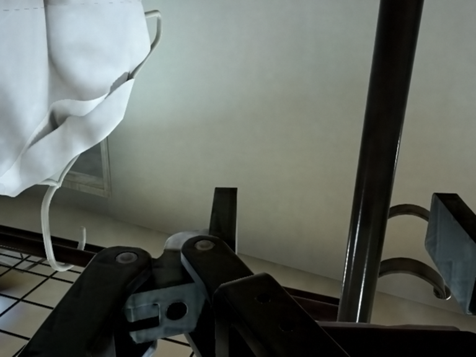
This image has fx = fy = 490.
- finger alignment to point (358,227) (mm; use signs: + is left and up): -29, -47
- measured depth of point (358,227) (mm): 258
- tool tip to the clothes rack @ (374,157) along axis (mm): 73
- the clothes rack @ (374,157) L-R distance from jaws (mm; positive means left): -33
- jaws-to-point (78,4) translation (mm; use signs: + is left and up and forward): +180, +52, +295
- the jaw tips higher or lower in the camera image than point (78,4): lower
